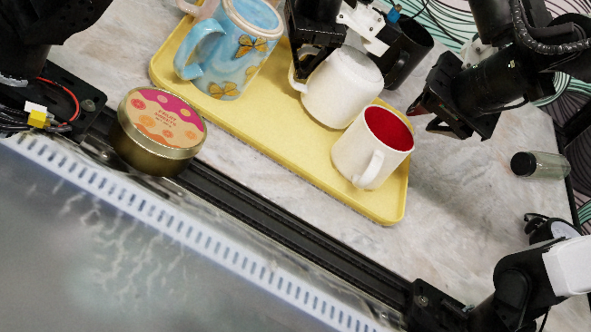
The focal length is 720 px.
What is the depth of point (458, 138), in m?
0.873
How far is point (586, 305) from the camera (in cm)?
107.6
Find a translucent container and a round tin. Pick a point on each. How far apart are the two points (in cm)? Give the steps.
Translucent container: pixel (549, 163), depth: about 122.9 cm
Round tin: pixel (151, 164), depth: about 74.8 cm
Offset across the image: about 57.9 cm
Depth offset = 122.9 - 74.8 = 48.1 cm
Distance = sqrt(offset across the image^2 + depth offset^2) = sqrt(57.9^2 + 48.1^2) = 75.3 cm
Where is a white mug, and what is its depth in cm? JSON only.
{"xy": [370, 151], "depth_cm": 90.6}
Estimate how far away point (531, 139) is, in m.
1.369
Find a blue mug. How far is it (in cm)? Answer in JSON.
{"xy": [209, 60], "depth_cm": 87.6}
